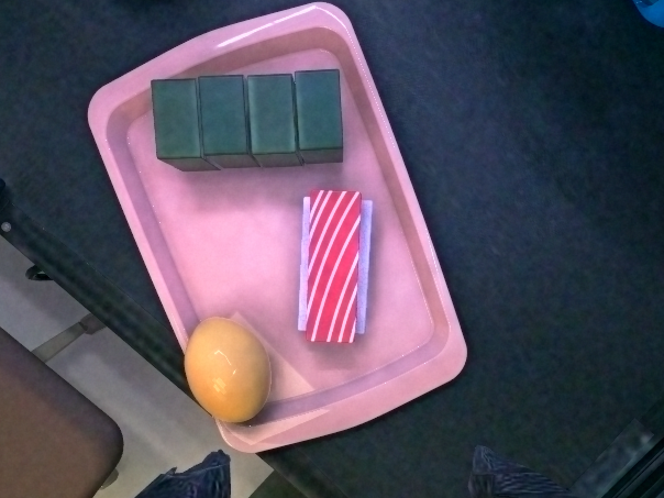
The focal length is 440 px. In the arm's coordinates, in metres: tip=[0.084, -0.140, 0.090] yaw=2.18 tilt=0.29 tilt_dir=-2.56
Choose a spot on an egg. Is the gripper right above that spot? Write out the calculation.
Egg: pixel (219, 367)
Going straight down, the gripper lands at: (344, 340)
Gap right in the picture ≈ -0.062 m
Gap up in the picture ≈ -0.005 m
Picture right, in the arm's axes = (cos(yaw), sin(yaw)) = (cos(2.18), sin(2.18)) = (-0.572, 0.820)
Picture up, in the arm's axes = (-sin(yaw), cos(yaw)) = (-0.820, -0.572)
Move = gap right * picture right + gap up * picture up = -0.062 * (-0.572, 0.820) + (-0.005) * (-0.820, -0.572) = (0.040, -0.048) m
Target = tip + move = (0.084, -0.140) + (0.040, -0.048) = (0.124, -0.188) m
Distance to move = sqrt(0.040^2 + (-0.048)^2) = 0.062 m
Lined up (within 0.02 m)? 0.062 >= 0.02, so no
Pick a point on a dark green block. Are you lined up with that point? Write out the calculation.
Dark green block: pixel (322, 120)
Going straight down, the gripper lands at: (344, 340)
Gap right in the picture ≈ -0.011 m
Gap up in the picture ≈ 0.114 m
Picture right, in the arm's axes = (cos(yaw), sin(yaw)) = (cos(2.18), sin(2.18)) = (-0.572, 0.820)
Picture up, in the arm's axes = (-sin(yaw), cos(yaw)) = (-0.820, -0.572)
Move = gap right * picture right + gap up * picture up = -0.011 * (-0.572, 0.820) + 0.114 * (-0.820, -0.572) = (-0.087, -0.074) m
Target = tip + move = (0.084, -0.140) + (-0.087, -0.074) = (-0.003, -0.214) m
Distance to move = sqrt((-0.087)^2 + (-0.074)^2) = 0.114 m
Lined up (within 0.02 m)? 0.114 >= 0.02, so no
